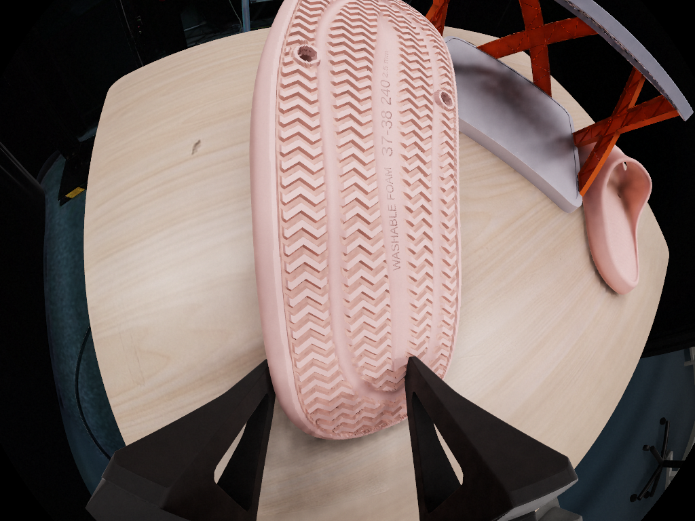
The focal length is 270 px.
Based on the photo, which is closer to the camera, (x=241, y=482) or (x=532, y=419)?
(x=241, y=482)

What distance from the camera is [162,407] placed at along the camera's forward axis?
11.3 centimetres

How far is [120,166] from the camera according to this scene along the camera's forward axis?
0.531ft

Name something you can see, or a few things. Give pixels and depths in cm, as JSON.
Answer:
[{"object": "shoe rack", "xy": [535, 148], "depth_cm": 22.0}]

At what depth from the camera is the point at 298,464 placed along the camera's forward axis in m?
0.12

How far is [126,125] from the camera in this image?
17.8 cm

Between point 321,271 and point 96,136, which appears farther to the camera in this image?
point 96,136

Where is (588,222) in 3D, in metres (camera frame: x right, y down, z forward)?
(0.256, -0.040, 0.206)

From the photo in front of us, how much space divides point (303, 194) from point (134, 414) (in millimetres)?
162

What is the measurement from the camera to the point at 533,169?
20.3 centimetres

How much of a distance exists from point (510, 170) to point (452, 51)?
21.6 cm

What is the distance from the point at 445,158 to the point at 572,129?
0.35 metres

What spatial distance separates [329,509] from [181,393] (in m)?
0.11

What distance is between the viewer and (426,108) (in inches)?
4.28

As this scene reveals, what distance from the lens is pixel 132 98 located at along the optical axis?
0.19m

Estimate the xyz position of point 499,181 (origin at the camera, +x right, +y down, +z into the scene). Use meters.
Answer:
(0.134, -0.070, 0.206)

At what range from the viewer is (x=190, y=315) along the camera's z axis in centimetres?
13.5
